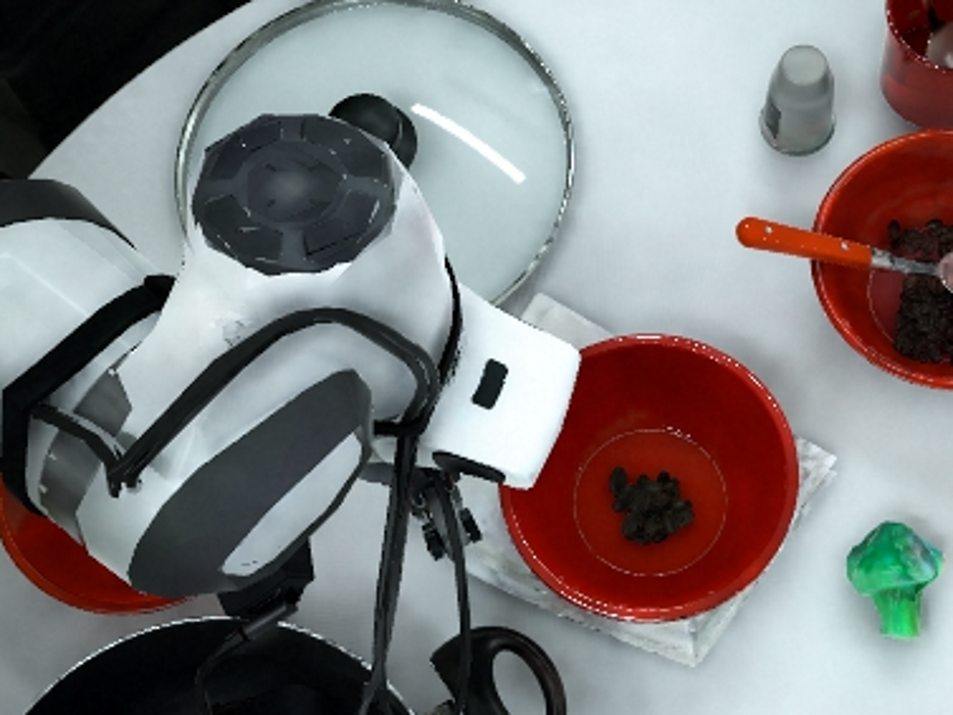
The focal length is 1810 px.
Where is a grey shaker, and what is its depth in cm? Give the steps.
Location: (802, 114)
Opposite edges: (766, 101), (833, 101)
Size in the image = 833 - 766 = 67 px
True size ≈ 4.0 cm
Distance from the camera = focal length × true size / size in the image = 1810 × 4.0 / 67 = 108.1 cm
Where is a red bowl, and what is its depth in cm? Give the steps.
Location: (724, 405)
Opposite edges: (584, 606), (733, 359)
Size in the image = √((733 - 584)² + (606 - 359)²) = 288 px
True size ≈ 16.0 cm
Distance from the camera = focal length × true size / size in the image = 1810 × 16.0 / 288 = 100.6 cm
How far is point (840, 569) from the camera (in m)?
1.014
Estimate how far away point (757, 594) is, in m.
1.011
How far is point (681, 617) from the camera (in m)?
0.947
